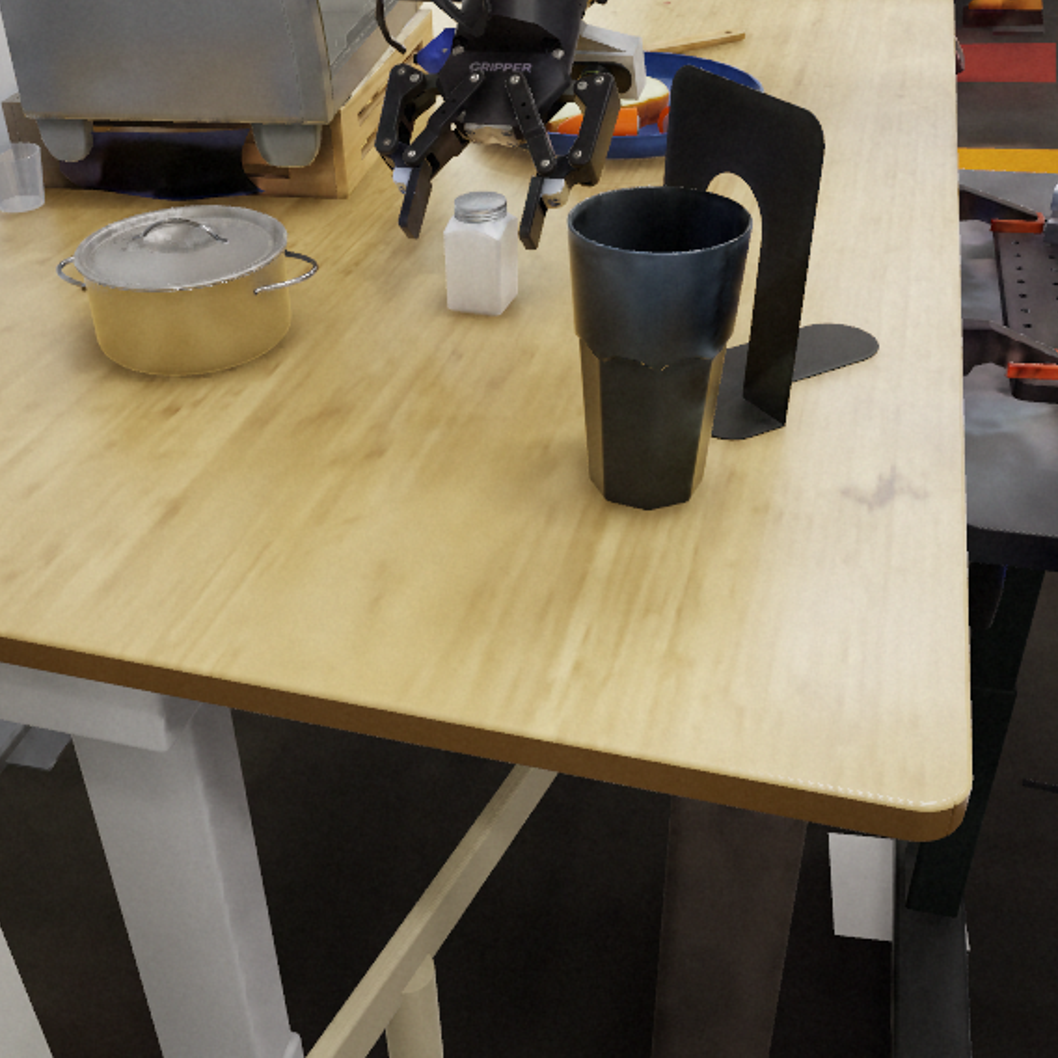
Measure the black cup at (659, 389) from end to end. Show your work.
Real size ≈ 14.4 cm
Endpoints: (659, 186), (659, 508)
Size in the image = 508 − 186 = 322 px
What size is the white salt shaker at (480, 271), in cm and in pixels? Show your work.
Real size ≈ 5.7 cm
Endpoints: (480, 223), (480, 314)
Size in the image = 314 − 223 = 91 px
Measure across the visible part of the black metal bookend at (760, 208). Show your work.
Real size ≈ 14.6 cm
Endpoints: (736, 82), (793, 381)
Size in the image = √((793 − 736)² + (381 − 82)²) = 304 px
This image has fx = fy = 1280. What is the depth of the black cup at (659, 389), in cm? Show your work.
Distance = focal length × real size / size in the image = 1280 × 14.4 / 322 = 57.2 cm
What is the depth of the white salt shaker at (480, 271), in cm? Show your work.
Distance = focal length × real size / size in the image = 1280 × 5.7 / 91 = 80.2 cm
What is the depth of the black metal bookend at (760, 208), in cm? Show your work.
Distance = focal length × real size / size in the image = 1280 × 14.6 / 304 = 61.5 cm
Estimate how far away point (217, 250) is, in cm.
71.5
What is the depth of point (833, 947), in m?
1.364
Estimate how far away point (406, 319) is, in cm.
77.1
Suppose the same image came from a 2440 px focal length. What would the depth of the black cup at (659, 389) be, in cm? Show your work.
Distance = focal length × real size / size in the image = 2440 × 14.4 / 322 = 109.1 cm
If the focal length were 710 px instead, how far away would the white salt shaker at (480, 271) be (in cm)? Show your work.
Distance = focal length × real size / size in the image = 710 × 5.7 / 91 = 44.5 cm
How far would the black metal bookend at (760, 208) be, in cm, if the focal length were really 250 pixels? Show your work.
Distance = focal length × real size / size in the image = 250 × 14.6 / 304 = 12.0 cm
